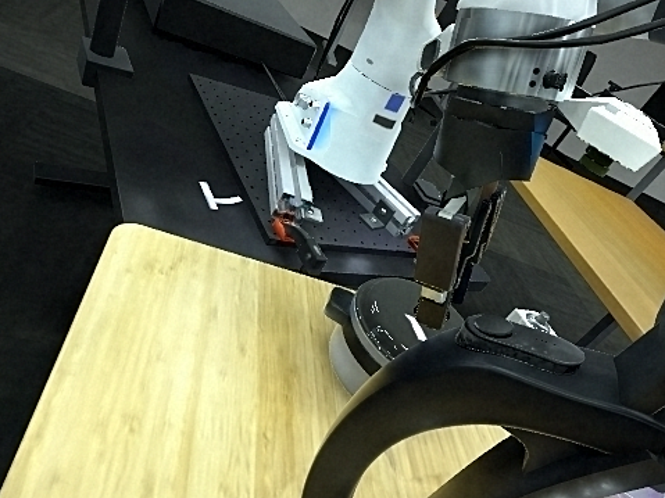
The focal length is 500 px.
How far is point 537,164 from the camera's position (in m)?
1.857

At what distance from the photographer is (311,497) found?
0.765ft

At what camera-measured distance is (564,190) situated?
1.726m

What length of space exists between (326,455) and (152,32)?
1043 mm

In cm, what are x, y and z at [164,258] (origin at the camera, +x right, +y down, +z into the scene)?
(-15.1, 0.9, 45.2)

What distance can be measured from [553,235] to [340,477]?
4.322 feet

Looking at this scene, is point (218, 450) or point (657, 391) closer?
point (657, 391)

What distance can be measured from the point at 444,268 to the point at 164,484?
22.3cm

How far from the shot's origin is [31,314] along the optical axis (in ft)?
4.113

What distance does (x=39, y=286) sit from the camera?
1.327 meters

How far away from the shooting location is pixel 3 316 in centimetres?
121.4

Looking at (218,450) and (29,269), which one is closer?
(218,450)

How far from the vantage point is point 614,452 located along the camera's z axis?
0.161m

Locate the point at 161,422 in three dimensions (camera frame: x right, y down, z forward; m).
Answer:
(-0.113, 0.114, 0.333)

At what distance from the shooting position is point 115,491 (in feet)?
0.945

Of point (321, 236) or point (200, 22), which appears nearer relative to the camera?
point (321, 236)

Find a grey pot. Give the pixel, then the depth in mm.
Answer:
(350, 343), 412 mm

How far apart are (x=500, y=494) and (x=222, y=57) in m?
1.115
